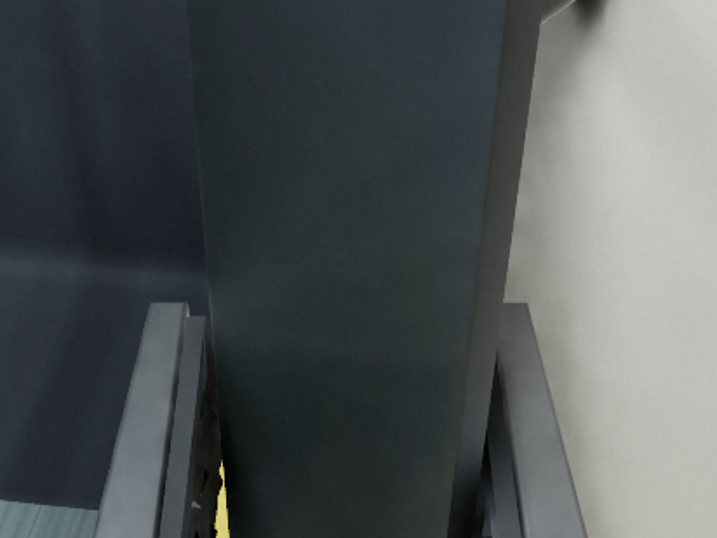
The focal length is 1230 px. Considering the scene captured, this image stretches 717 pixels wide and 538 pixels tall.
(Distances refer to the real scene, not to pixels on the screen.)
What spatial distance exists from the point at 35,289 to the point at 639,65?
1.892 meters

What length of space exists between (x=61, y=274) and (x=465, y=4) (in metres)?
1.919

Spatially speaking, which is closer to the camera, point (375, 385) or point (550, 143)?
point (375, 385)

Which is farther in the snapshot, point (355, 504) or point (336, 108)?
point (355, 504)

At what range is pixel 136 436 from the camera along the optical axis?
11.8 centimetres

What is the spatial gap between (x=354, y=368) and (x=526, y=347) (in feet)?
0.081

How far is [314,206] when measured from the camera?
101mm

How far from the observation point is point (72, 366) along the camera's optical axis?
6.039 ft

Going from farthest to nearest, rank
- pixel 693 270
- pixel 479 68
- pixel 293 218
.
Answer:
pixel 693 270, pixel 293 218, pixel 479 68

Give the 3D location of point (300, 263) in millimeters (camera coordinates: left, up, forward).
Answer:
(5, 0, 106)

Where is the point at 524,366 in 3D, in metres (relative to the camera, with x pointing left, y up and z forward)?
(-0.017, -0.010, 0.125)

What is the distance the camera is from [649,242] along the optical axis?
12.7 centimetres

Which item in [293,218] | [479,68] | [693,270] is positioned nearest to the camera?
[479,68]

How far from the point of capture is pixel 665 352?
0.134 m

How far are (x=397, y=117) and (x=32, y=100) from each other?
5.674ft

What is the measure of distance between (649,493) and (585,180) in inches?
1.66

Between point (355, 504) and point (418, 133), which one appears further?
point (355, 504)

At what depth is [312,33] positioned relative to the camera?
0.090 meters

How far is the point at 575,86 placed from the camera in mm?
123

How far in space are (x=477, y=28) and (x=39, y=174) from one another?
1.823 m

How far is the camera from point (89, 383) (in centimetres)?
181.8

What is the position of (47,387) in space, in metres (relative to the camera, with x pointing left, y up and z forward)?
(0.457, -0.174, 1.813)

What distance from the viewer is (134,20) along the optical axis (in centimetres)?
162.5
